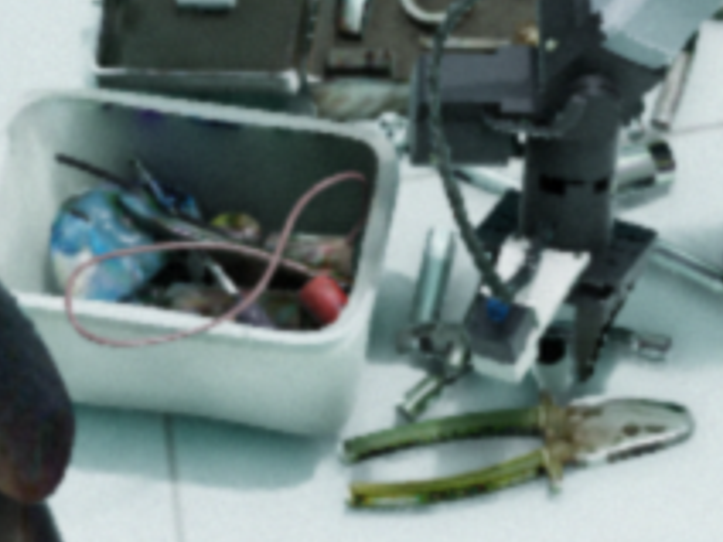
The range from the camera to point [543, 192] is 3.0 meters.
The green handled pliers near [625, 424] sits 3.0 meters from the camera.
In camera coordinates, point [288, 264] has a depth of 3.1 meters.
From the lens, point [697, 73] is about 3.2 meters away.
